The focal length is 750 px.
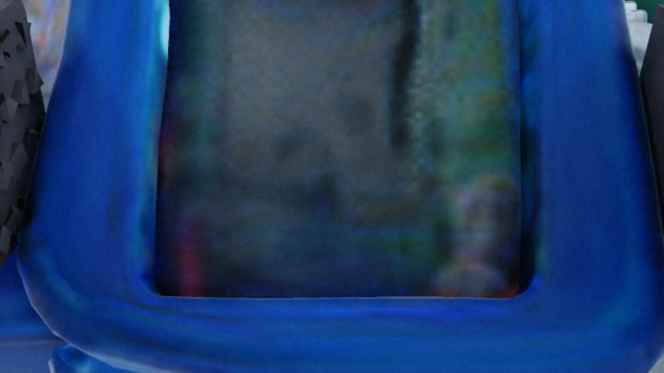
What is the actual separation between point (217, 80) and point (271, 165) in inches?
0.54

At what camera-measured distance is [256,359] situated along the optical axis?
0.248ft

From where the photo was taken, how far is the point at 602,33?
0.09 meters

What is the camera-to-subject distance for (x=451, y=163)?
8.9 centimetres

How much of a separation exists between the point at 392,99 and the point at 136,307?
39 millimetres

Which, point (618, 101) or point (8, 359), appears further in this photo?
point (8, 359)

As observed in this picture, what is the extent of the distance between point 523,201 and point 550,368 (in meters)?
0.02

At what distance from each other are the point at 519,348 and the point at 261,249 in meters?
0.03

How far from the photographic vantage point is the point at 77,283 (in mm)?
79

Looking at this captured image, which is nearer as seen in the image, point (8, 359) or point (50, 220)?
point (50, 220)

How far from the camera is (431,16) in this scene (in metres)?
0.10

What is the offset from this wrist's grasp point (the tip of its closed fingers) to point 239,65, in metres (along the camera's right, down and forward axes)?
(-0.013, -0.005, 0.003)

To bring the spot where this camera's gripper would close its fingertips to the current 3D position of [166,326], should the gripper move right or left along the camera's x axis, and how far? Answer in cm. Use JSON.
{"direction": "left", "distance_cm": 1.8}

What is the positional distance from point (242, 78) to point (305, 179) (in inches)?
0.64

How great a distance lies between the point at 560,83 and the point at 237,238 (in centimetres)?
4.1

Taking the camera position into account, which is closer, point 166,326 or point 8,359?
point 166,326

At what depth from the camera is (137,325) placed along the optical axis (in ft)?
0.25

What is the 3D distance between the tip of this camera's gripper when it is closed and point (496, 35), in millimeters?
22

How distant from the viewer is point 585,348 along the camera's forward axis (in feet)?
0.25

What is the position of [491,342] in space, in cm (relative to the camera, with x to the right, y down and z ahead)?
(1.6, 1.6, 7.5)

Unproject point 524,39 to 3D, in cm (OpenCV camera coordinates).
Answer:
(2.4, -1.8, 9.3)

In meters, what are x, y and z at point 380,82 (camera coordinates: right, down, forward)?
(0.006, -0.013, 0.094)

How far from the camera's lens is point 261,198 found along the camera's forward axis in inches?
3.47

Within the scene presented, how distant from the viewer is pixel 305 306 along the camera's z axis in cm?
7.7
